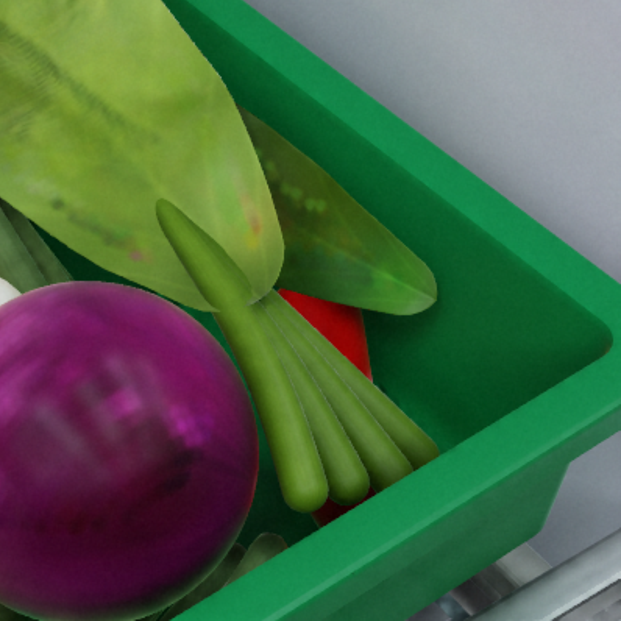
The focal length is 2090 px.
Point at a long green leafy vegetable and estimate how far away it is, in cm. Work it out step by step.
Pixel: (198, 178)
Edge pixels: (40, 226), (206, 59)
Size in the image = sqrt((206 - 40)^2 + (226 - 59)^2) = 235 px
Physical size: about 5.4 cm
Depth = focal length * physical size / size in the image = 2090 * 5.4 / 235 = 48.0 cm
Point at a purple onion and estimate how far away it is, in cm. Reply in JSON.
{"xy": [94, 492], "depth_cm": 37.9}
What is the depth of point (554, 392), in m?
0.412
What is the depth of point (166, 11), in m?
0.475
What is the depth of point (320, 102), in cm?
47.9
